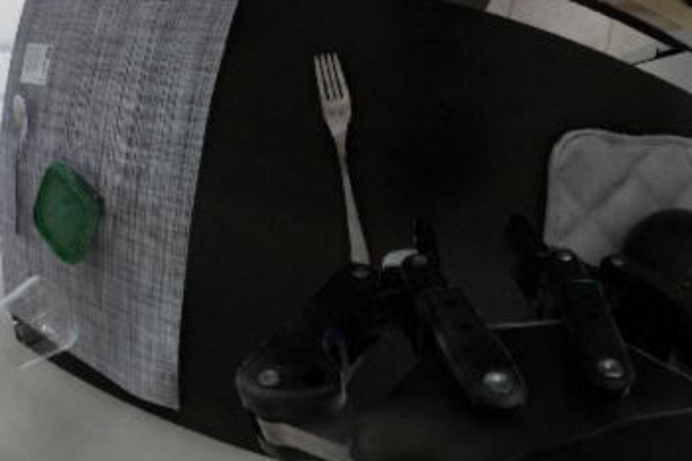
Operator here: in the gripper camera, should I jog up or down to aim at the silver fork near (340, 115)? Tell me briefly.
Up, toward the silver fork.
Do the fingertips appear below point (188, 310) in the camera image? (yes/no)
No.
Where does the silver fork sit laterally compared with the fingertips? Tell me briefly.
Should be 73 mm left.
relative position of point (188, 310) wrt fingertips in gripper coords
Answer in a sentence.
The fingertips need to go 238 mm left, 144 mm down and 135 mm forward.
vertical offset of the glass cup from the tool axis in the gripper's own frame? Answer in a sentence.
Shift 130 mm down to line up.
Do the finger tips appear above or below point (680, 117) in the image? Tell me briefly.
In the image, the finger tips are below point (680, 117).
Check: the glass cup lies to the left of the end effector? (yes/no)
yes
